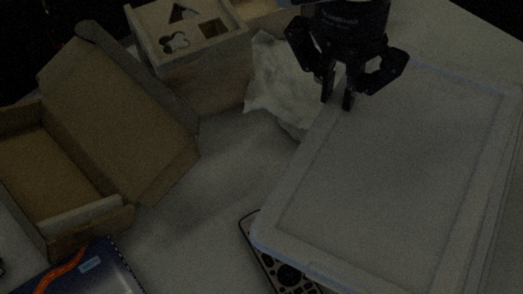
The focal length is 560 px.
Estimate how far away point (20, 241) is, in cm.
76.2
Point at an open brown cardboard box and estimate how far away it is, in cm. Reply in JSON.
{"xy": [59, 152], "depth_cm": 84.1}
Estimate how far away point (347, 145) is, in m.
0.63
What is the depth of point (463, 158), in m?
0.61
